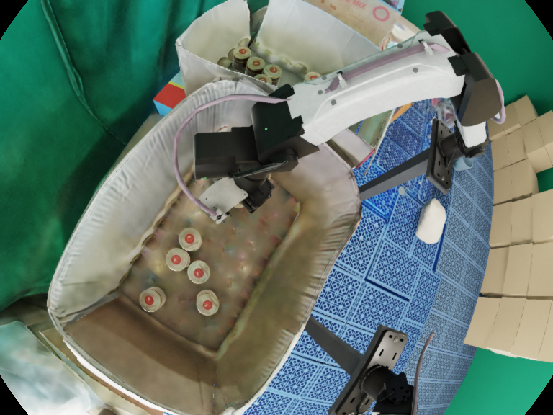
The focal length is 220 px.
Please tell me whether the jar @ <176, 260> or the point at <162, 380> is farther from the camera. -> jar @ <176, 260>
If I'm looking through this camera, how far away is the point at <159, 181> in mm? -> 380
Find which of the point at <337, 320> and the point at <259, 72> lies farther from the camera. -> point at <337, 320>
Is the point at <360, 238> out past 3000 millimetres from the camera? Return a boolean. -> false
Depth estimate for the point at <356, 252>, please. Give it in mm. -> 1361
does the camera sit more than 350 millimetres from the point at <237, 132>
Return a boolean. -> false
